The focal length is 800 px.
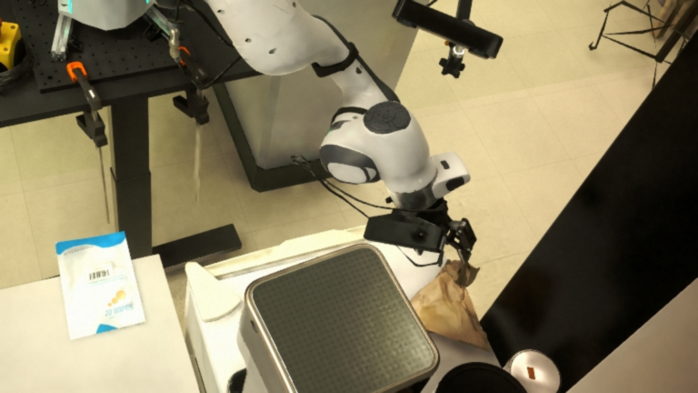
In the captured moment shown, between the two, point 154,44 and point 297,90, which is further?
point 297,90

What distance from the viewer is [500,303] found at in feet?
4.640

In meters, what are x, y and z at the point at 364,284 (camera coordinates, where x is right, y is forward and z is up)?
(0.021, 1.044, -0.114)

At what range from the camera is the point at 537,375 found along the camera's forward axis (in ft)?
4.153

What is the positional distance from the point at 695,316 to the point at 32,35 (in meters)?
1.433

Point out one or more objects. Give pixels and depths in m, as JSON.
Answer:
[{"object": "crumpled brown paper bag", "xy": [453, 312], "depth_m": 1.393}]

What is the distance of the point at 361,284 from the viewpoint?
3.421 feet

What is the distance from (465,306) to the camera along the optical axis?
55.36 inches

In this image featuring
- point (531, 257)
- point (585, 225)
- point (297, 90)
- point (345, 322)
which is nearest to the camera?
point (345, 322)

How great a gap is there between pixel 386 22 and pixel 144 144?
74.3 centimetres

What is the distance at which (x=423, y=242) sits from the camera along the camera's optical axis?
1248 mm

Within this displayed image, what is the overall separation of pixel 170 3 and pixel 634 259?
727mm

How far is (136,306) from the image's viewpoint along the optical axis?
1.489 metres

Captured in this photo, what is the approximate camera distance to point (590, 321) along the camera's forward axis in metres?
1.188

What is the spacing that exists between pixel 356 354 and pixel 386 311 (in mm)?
74

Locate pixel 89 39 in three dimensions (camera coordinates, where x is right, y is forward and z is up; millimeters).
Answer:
(-511, 1576, 309)

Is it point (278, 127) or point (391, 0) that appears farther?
point (278, 127)

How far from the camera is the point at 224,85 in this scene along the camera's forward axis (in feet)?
8.644
